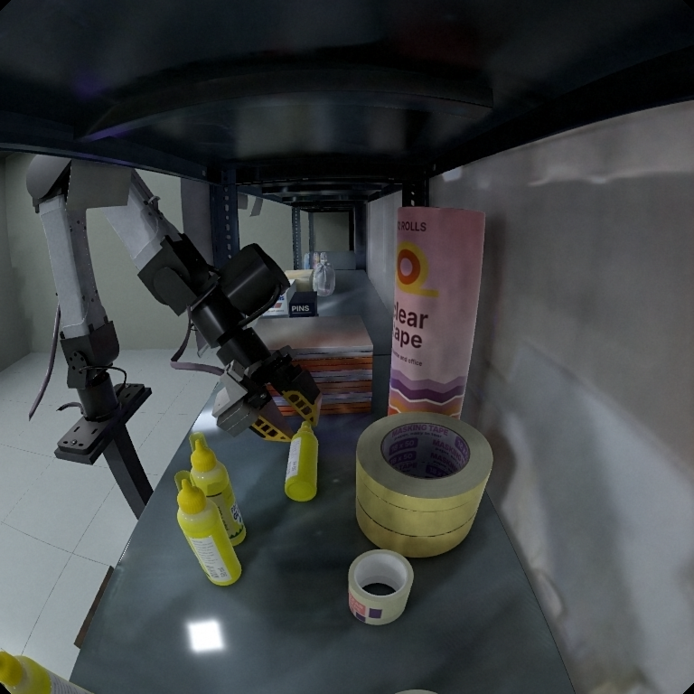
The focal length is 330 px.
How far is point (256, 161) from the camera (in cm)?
47.8
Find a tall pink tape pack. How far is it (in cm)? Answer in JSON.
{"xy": [433, 256], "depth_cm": 29.6}
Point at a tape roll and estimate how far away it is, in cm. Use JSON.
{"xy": [370, 529], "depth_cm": 26.6}
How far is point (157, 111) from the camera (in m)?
0.17
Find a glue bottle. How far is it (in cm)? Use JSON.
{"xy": [211, 551], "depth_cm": 20.1}
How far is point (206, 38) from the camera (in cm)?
11.0
